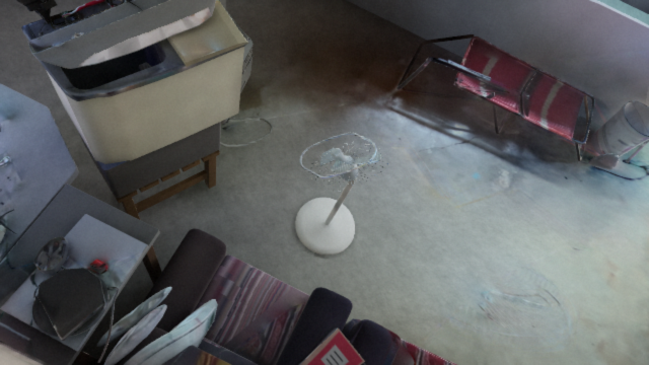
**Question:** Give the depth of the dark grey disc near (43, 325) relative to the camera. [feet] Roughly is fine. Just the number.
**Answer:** 5

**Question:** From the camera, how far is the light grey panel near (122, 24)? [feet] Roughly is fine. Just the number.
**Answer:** 5

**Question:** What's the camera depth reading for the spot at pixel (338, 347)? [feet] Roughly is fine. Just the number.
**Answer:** 7

